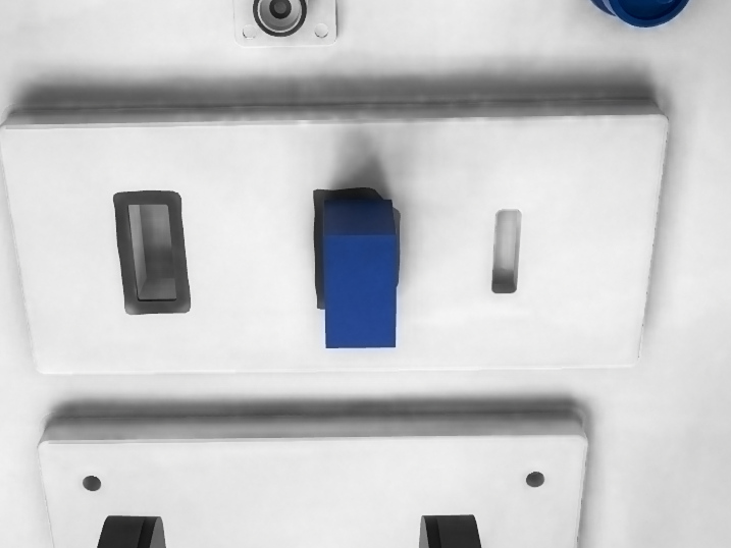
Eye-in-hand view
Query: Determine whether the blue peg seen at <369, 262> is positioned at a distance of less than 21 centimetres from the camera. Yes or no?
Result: yes
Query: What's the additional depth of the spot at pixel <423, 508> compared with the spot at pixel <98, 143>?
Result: I'd say 3.5 centimetres.
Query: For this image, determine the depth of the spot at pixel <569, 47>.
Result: Maybe 17.5 centimetres.
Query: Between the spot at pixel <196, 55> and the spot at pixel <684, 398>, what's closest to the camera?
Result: The spot at pixel <196, 55> is in front.
